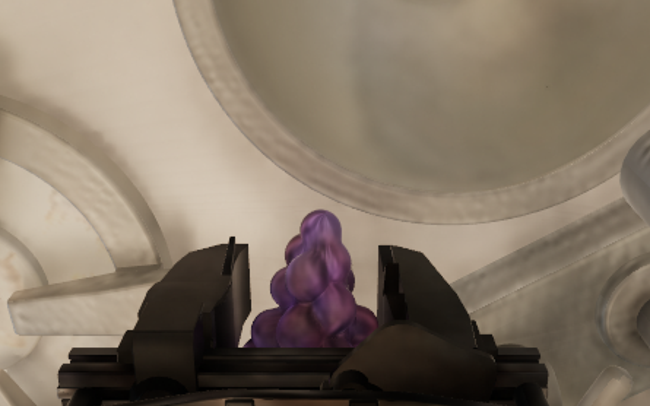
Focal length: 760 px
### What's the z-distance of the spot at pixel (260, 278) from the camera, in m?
~0.241 metres.

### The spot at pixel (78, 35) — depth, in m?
~0.212 metres.

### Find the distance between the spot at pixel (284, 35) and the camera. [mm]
~243 millimetres.

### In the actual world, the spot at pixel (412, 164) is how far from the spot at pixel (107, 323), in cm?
~10.4 centimetres.

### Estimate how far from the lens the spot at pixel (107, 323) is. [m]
~0.218 metres.

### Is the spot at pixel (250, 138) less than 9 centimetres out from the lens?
No.

